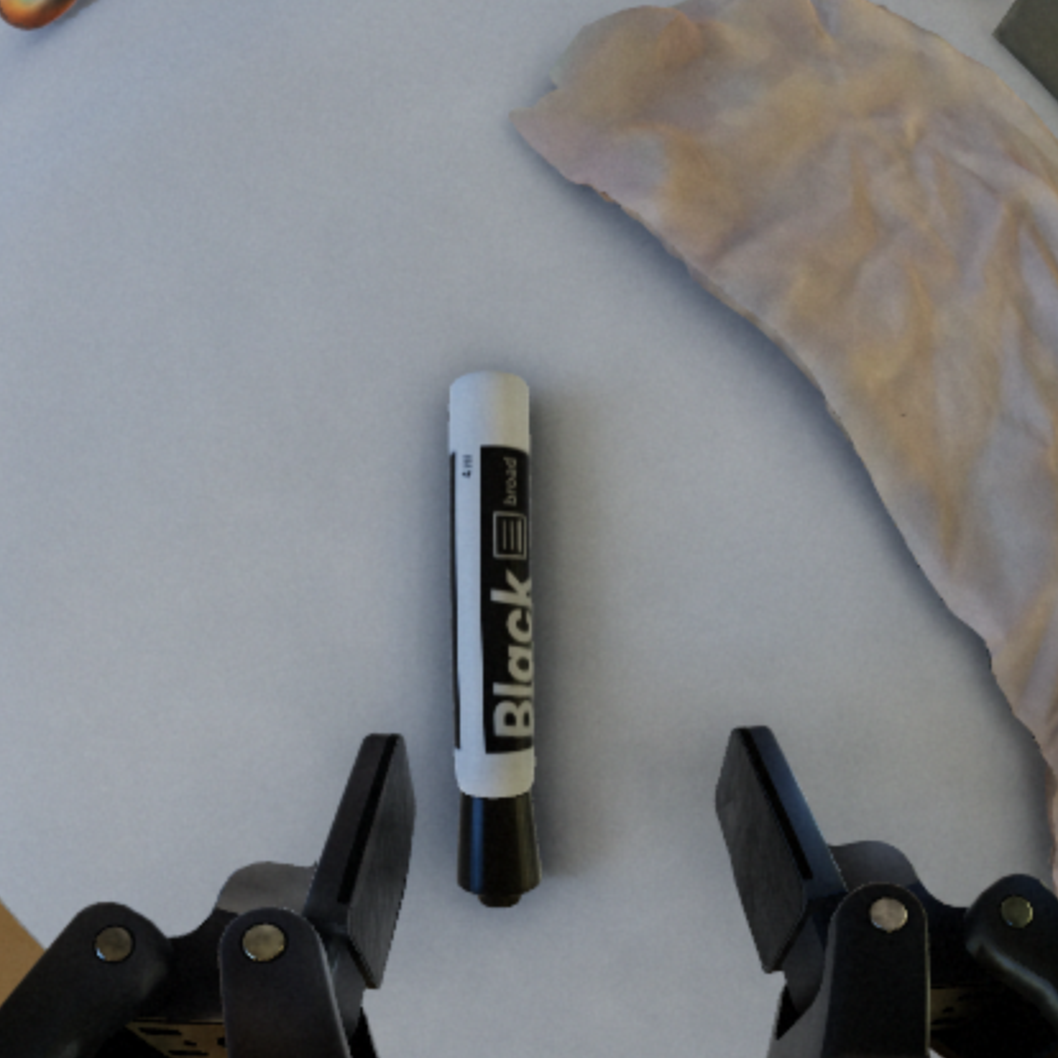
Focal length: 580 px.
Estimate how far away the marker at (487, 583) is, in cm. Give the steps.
Actual size ≈ 1.7 cm
Opposite edges: (450, 583), (531, 583)
Apparent size = 531 - 450 = 81 px
Distance from the camera = focal length · actual size / apparent size = 580 · 1.7 / 81 = 12.2 cm
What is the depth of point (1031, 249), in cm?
15.6
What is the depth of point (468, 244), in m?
0.153
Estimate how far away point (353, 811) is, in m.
0.069
